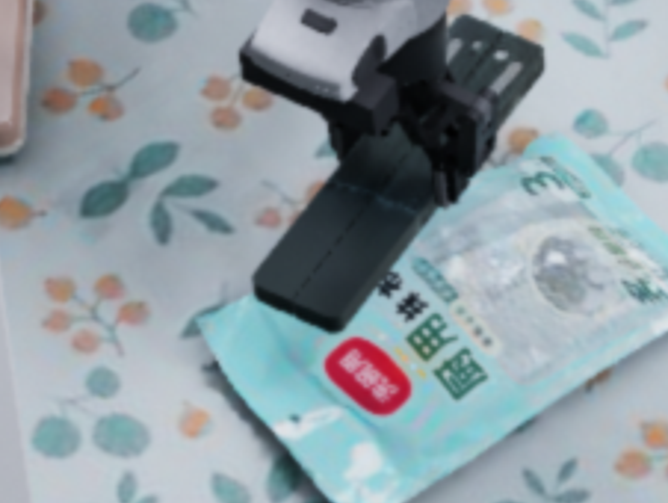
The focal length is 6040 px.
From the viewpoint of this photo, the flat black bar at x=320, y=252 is 3.52 metres away.
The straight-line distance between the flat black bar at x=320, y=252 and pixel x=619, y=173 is 0.22 metres.
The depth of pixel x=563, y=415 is 3.53 metres.
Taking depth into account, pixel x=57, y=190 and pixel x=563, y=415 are 0.34 metres apart.
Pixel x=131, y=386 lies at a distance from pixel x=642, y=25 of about 0.41 metres.
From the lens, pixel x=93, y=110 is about 3.66 metres away.
